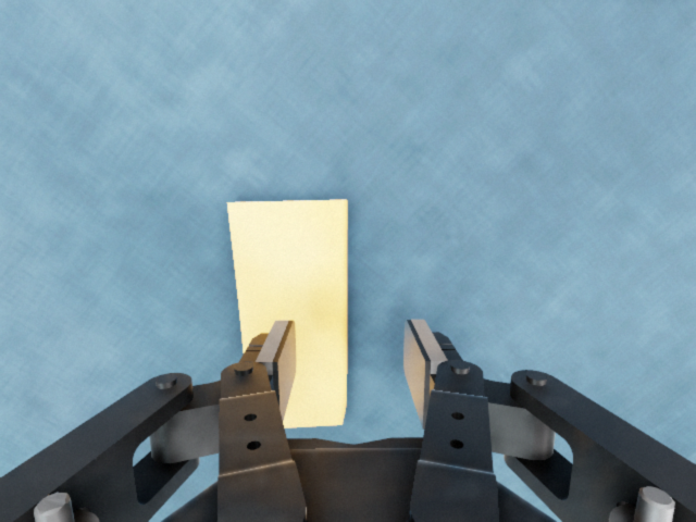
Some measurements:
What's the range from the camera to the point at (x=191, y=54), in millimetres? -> approximately 139 millimetres
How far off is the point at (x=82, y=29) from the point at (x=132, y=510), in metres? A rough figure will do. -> approximately 0.14 metres
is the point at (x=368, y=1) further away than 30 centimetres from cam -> no
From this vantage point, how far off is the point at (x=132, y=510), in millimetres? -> approximately 90 millimetres
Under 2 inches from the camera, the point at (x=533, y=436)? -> no
